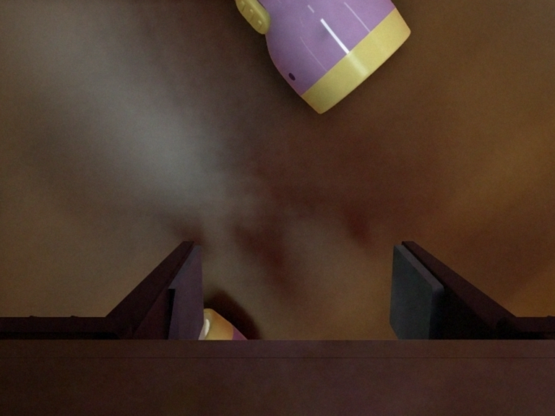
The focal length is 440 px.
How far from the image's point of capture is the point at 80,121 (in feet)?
0.599

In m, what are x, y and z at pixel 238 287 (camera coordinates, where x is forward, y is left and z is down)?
(0.205, 0.018, 0.037)

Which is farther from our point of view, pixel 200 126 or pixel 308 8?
pixel 200 126

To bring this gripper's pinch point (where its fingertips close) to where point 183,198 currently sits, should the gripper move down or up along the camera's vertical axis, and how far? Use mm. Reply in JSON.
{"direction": "up", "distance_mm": 30}

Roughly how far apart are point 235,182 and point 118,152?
0.051m

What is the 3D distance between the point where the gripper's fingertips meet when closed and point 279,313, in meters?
0.064

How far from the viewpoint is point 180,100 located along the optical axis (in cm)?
18.4

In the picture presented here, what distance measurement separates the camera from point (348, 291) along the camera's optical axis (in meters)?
0.210

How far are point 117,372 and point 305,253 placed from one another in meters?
0.148

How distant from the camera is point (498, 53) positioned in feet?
0.629

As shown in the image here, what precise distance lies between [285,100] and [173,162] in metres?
0.055

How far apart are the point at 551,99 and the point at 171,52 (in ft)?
0.551

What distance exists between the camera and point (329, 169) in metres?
0.196

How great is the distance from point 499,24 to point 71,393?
20.7 centimetres

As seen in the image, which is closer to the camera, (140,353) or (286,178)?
(140,353)

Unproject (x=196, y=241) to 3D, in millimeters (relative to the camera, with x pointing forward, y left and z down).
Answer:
(198, 36, 15)

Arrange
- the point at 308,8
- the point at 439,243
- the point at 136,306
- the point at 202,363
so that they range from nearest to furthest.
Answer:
the point at 202,363, the point at 136,306, the point at 308,8, the point at 439,243

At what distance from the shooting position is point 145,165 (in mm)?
189

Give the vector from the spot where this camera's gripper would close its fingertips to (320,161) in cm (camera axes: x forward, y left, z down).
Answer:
(4.4, -1.2, -4.7)

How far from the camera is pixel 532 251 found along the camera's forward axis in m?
0.214

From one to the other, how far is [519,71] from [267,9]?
119mm

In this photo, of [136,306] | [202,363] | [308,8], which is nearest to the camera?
[202,363]

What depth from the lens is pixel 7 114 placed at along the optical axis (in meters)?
0.179

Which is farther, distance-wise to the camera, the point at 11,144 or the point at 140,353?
the point at 11,144

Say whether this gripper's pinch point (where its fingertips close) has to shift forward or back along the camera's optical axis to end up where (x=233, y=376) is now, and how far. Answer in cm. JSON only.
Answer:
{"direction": "back", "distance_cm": 9.1}

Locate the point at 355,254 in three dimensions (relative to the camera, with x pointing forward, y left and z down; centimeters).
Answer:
(20.7, -3.7, 2.2)

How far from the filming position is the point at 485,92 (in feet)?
0.640
